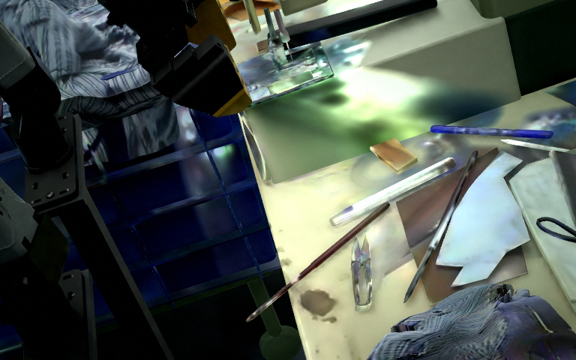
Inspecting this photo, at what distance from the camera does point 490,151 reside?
1248 millimetres

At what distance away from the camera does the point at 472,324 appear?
102.4 cm

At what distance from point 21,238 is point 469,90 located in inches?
21.57

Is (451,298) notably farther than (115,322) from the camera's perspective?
No

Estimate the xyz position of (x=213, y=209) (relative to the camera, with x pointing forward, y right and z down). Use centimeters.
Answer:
(182.0, -12.4, 4.9)

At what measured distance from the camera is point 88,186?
1714 millimetres

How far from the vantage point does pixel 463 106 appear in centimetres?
130.1

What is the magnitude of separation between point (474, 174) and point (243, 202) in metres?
0.665

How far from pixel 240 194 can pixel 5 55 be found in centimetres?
56.5

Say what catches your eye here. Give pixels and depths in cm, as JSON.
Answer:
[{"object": "white paper", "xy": [470, 239], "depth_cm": 113.2}, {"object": "white slab", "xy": [528, 183], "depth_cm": 115.2}, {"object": "metal thread snips", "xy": [360, 257], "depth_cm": 117.2}]

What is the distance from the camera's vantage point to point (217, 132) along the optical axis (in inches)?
68.11

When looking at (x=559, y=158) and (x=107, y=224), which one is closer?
(x=559, y=158)

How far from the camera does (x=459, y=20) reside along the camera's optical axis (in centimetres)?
126.7

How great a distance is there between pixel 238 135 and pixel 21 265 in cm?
68.0

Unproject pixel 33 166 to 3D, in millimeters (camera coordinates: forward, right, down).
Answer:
(1446, -337, -17)

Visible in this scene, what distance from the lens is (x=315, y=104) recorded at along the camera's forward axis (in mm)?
1262

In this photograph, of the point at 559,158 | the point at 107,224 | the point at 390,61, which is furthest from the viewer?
the point at 107,224

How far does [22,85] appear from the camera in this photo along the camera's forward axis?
53.93 inches
